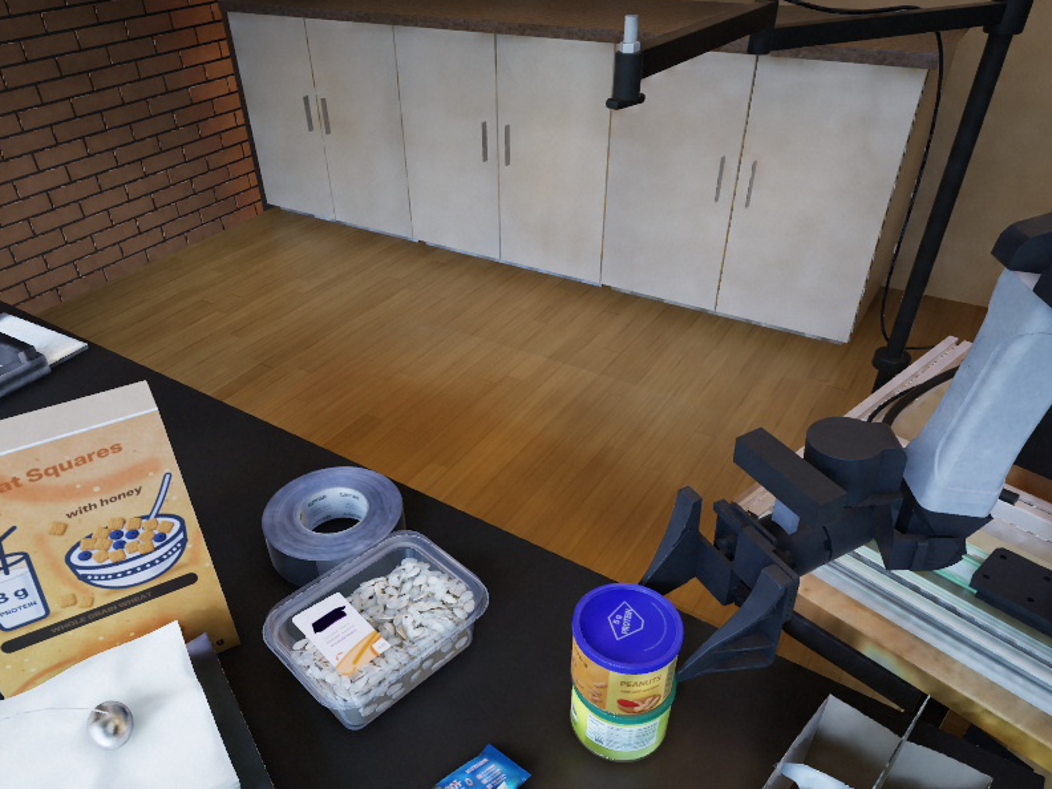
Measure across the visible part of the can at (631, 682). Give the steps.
Physical size: about 8.0 cm
Opposite edges: (571, 671), (670, 689)
Size in the image = sqrt((670 - 571)^2 + (689 - 671)^2) = 101 px
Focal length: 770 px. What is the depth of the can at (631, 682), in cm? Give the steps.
Depth = focal length * physical size / size in the image = 770 * 8.0 / 101 = 61.0 cm
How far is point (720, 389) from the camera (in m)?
2.400
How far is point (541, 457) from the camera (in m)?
2.164
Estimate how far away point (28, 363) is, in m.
1.155
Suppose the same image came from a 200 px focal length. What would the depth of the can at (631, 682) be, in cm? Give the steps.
Depth = focal length * physical size / size in the image = 200 * 8.0 / 101 = 15.8 cm
